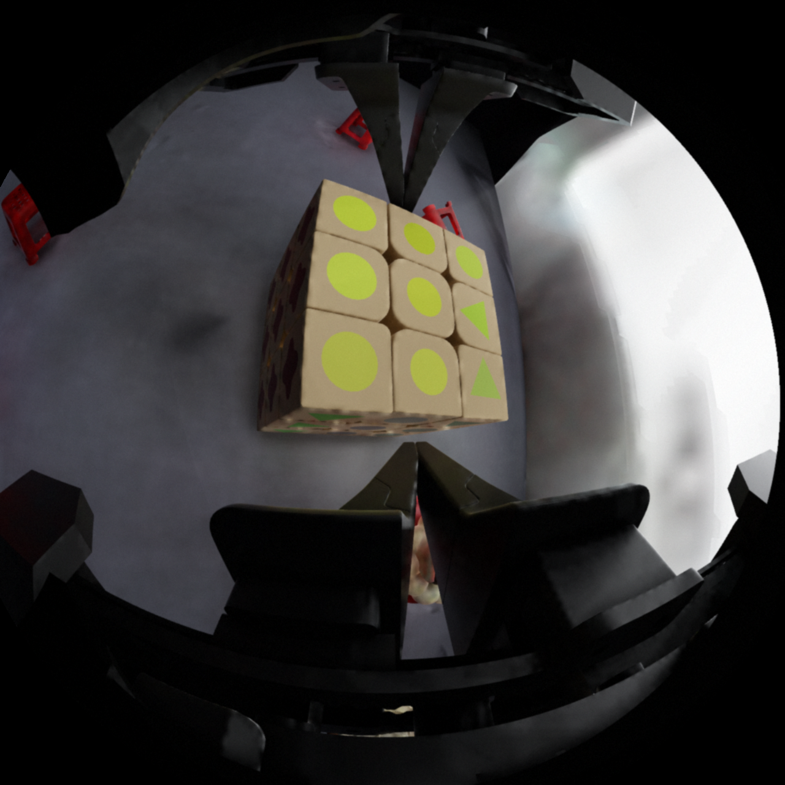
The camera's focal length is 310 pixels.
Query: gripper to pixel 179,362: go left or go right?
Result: left
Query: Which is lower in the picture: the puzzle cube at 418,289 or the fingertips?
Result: the fingertips
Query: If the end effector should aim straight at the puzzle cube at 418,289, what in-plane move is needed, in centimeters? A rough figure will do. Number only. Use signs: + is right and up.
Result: (0, 6)
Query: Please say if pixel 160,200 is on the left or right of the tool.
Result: left
